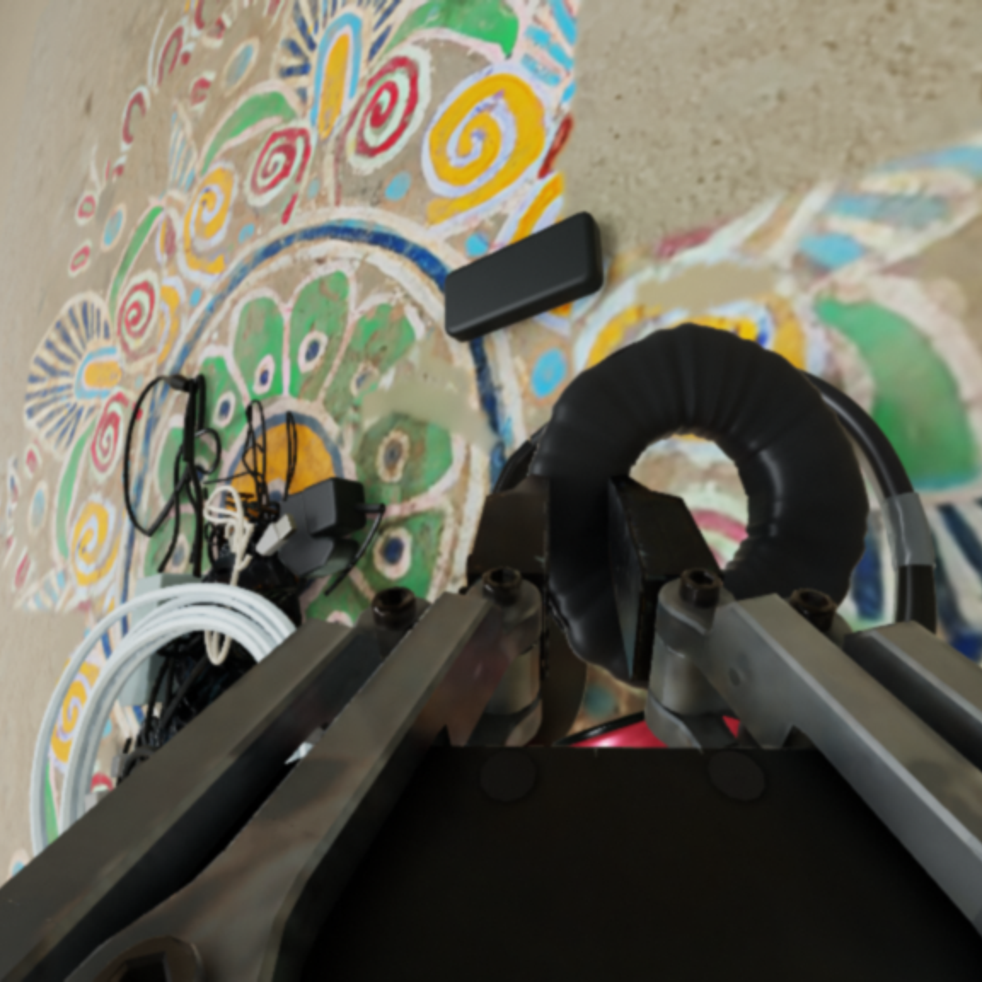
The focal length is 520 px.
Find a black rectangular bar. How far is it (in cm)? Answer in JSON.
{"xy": [503, 285], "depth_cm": 28.9}
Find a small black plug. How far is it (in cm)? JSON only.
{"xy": [317, 512], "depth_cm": 32.3}
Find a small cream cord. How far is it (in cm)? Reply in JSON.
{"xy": [237, 542], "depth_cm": 33.1}
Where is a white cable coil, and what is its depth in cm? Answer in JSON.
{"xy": [94, 706], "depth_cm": 31.1}
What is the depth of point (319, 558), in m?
0.322
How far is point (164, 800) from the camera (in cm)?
3.4
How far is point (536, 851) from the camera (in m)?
0.038
